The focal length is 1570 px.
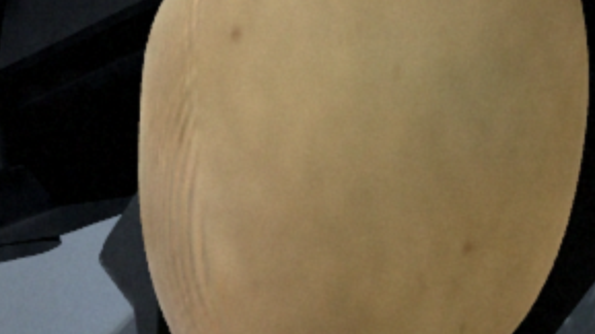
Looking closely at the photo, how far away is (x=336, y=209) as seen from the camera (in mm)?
158

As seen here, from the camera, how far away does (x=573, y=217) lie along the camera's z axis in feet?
0.805

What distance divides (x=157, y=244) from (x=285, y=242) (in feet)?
0.066

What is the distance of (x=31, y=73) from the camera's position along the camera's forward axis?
44.2 cm

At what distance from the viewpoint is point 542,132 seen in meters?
0.165

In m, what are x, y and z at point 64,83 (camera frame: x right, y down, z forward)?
(-0.064, -0.023, 0.436)

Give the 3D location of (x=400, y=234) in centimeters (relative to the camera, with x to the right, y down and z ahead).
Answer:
(1.0, 0.7, 16.0)

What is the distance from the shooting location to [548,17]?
0.540 ft

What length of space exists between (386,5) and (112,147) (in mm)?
325

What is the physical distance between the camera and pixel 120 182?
0.476m

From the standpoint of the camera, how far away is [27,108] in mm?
449

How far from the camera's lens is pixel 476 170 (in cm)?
16.1

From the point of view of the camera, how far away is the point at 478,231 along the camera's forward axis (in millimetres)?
164

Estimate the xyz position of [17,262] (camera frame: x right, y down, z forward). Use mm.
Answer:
(-206, 71, 1182)
